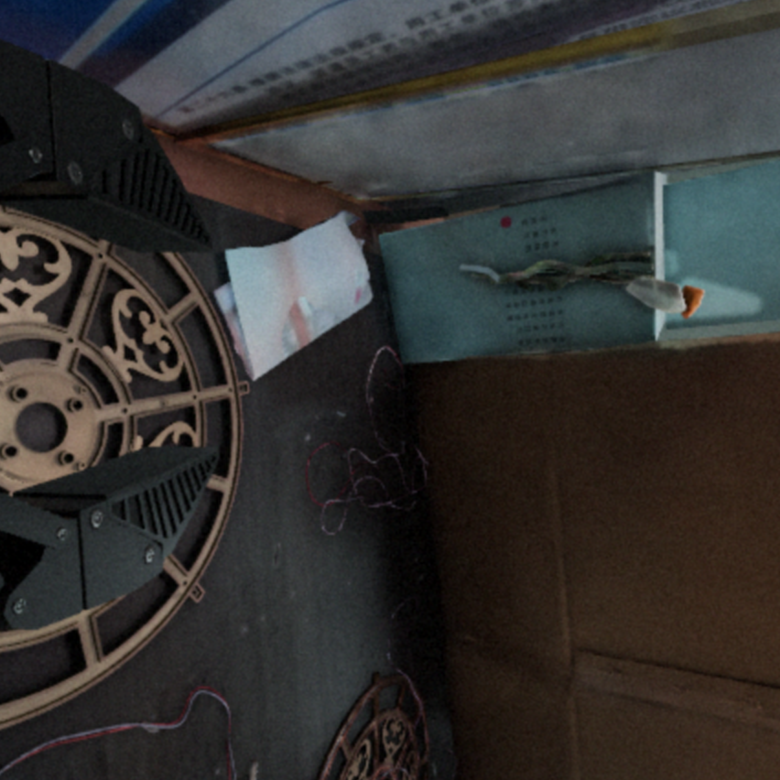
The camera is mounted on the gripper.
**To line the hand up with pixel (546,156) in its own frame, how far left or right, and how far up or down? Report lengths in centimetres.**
Right: 17.3 centimetres; up: 15.1 centimetres

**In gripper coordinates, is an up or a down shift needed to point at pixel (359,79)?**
Up

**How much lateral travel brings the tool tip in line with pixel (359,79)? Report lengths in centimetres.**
Right: 4.5 centimetres

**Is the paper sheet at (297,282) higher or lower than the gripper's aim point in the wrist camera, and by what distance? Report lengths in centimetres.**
Up: 5.4 centimetres

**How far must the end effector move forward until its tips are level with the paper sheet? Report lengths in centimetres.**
~23.8 centimetres

